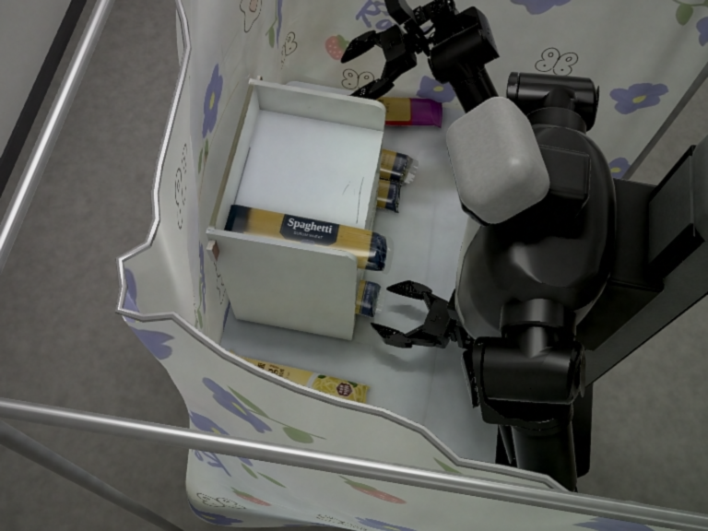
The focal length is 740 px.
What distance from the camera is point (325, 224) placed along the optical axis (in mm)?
1321

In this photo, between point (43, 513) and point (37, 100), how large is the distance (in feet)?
4.668

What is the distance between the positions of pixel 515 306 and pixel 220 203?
1.771 ft

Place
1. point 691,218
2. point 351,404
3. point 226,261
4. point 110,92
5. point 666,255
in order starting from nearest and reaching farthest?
point 351,404
point 691,218
point 666,255
point 226,261
point 110,92

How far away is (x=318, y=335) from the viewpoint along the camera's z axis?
5.261ft

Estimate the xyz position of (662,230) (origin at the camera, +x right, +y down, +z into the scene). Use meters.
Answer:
(0.428, -0.049, 1.030)

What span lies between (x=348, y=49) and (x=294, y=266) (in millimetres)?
552

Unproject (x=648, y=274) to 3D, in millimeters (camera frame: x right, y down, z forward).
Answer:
(418, 12, 1052)

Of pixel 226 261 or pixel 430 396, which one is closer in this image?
pixel 226 261

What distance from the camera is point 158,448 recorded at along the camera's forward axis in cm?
220.5

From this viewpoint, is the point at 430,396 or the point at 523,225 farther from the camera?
the point at 430,396

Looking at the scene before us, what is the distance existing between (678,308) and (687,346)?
1.478 metres

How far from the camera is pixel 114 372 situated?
229.1 centimetres

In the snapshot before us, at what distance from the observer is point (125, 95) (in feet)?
8.927

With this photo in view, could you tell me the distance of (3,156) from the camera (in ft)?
8.182

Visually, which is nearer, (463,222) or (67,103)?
(67,103)

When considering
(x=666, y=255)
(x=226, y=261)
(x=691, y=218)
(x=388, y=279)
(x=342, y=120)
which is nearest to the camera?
(x=691, y=218)

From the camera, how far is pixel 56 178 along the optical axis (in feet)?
8.402

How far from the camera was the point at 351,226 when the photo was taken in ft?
4.426

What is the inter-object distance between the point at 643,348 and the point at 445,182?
3.558ft

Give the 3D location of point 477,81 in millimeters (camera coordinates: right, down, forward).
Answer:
(240, -356, 1436)

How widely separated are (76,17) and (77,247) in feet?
3.201

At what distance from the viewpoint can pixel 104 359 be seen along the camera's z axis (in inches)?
90.80
